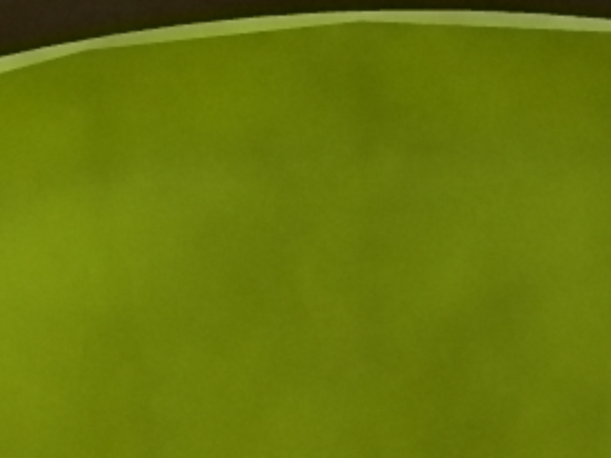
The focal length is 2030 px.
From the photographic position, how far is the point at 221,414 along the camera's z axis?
0.312 feet

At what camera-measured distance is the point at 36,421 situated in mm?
92

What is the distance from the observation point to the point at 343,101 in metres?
0.094

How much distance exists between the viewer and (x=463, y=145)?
0.307ft

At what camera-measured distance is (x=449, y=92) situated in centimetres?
9.3

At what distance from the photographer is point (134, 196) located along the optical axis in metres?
0.094

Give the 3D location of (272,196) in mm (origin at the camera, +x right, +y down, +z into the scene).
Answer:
(-2, -1, 94)

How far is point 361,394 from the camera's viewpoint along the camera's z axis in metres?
0.096

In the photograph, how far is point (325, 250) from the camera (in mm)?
95

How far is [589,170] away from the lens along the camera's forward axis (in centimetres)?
9.2

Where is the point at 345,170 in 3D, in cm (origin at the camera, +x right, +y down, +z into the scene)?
(0.2, -0.3, 9.5)
